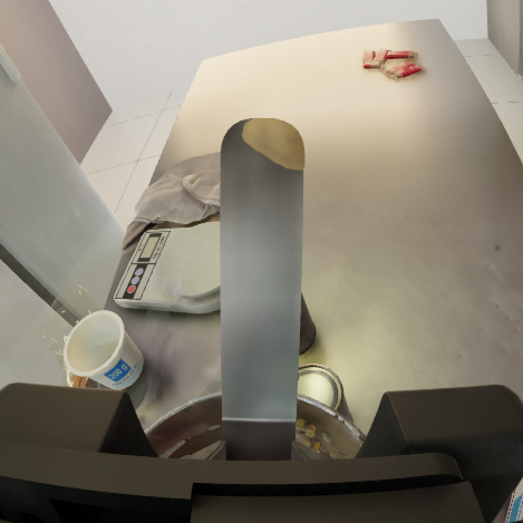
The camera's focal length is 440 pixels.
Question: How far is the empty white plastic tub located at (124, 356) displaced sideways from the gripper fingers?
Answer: 173 millimeters left.

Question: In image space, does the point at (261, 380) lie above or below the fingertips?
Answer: Above.

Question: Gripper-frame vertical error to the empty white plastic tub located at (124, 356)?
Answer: 215 millimeters down.

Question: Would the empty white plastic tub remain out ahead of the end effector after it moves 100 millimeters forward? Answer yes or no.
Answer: Yes.

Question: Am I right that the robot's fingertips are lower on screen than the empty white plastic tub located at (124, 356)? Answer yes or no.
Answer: Yes.

